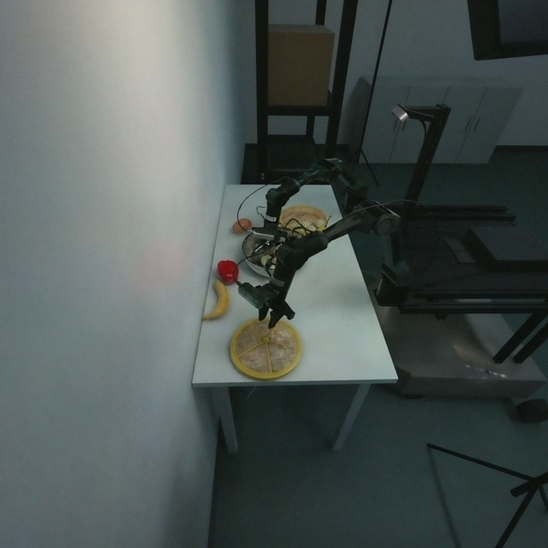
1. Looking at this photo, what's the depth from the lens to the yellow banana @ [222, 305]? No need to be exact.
42 inches.
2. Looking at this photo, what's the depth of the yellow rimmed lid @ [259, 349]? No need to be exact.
37 inches.
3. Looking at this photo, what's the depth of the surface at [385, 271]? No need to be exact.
41 inches.
